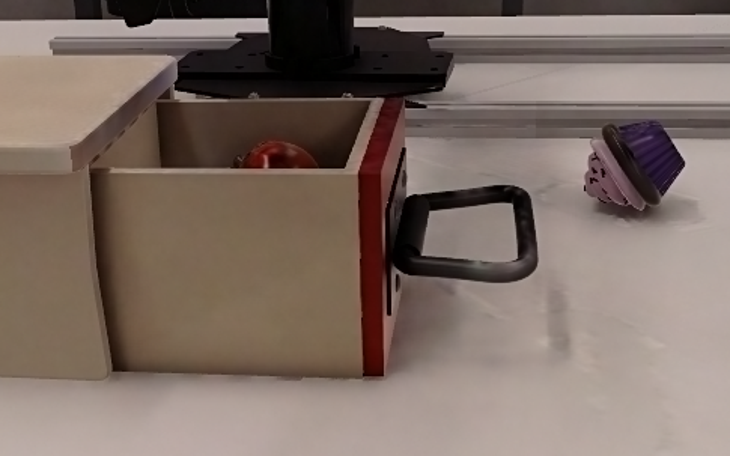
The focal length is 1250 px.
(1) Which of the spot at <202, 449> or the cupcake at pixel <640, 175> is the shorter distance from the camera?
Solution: spot at <202, 449>
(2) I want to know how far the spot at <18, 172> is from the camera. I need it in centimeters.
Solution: 46.8
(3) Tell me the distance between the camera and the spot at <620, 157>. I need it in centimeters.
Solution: 66.0
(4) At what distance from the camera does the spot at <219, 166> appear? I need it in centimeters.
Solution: 59.7
